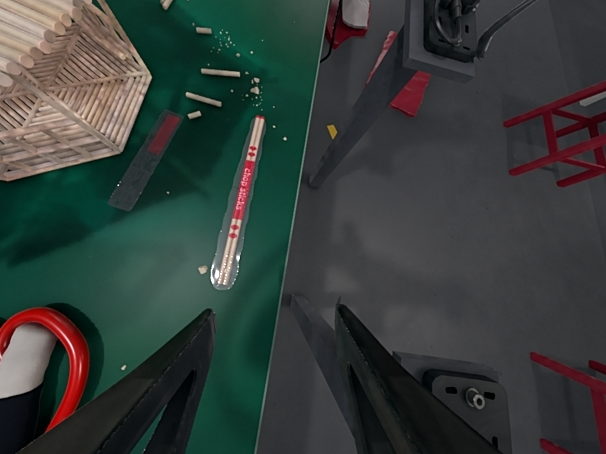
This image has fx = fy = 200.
Would moving the gripper 70 mm in its pointing direction leave it still before the wrapped chopsticks located at [240, 213]? (yes/no) Answer: Yes
The gripper needs to line up with the surface at [221, 57]; what side-to-side move does that take? Answer: Left 74 mm
Lining up with the wooden stick pavilion model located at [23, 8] — what's the left/right and up/down move for the gripper? Answer: Left 101 mm, up 121 mm
what in-plane offset gets the end effector aligned with the wrapped chopsticks located at [240, 213] in the wrist cam view Answer: Left 41 mm, up 4 mm
Looking down from my wrist, is the surface at [217, 410] off to my left? (yes/no) Answer: Yes
Describe the move, relative to the hand, that would put the fingertips at the surface at [78, 389]. Answer: Left 142 mm, down 94 mm, forward 22 mm
